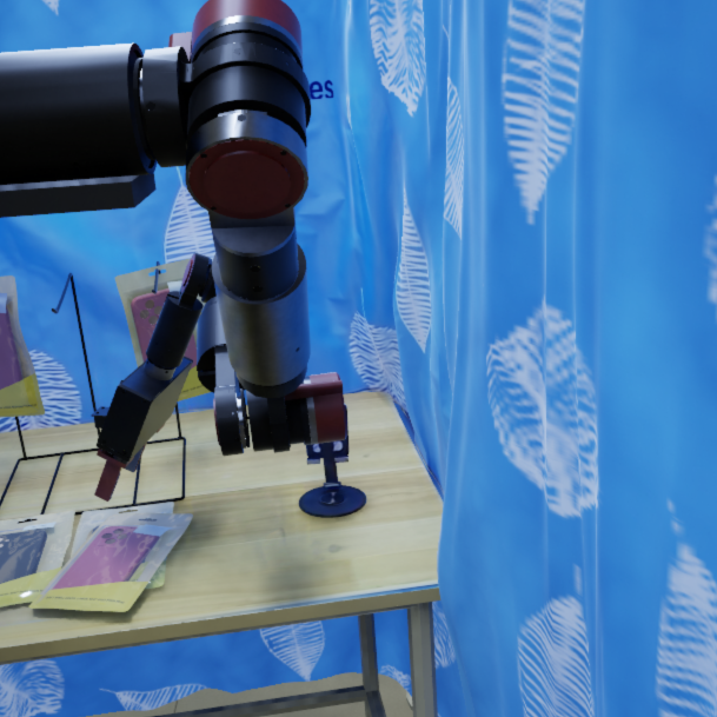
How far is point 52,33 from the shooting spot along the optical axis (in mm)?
1339

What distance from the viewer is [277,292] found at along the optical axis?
0.614 meters

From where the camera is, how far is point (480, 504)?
837 mm

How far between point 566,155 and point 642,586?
289mm

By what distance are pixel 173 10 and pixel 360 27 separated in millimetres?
360

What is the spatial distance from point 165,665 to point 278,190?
1.385 m

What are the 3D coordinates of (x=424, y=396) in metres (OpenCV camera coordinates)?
(0.089, 0.051, 1.223)

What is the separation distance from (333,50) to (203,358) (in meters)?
0.665

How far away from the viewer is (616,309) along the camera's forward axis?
0.560 m

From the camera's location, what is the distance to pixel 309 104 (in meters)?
0.573

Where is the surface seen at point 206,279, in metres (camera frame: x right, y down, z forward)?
(-0.173, -0.090, 1.028)

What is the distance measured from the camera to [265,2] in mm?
580

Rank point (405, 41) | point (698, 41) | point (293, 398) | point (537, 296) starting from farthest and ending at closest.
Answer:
point (405, 41), point (293, 398), point (537, 296), point (698, 41)

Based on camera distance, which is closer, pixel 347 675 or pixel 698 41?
pixel 698 41

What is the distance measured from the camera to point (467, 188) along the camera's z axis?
80.8 centimetres

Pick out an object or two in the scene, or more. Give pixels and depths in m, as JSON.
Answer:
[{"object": "dark phone case packet", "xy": [13, 546], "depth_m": 1.126}, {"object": "black phone stand", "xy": [350, 497], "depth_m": 1.203}, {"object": "pink phone case packet", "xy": [114, 568], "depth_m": 1.054}]

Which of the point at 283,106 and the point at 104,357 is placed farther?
the point at 104,357

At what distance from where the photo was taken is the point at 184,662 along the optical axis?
5.696 feet
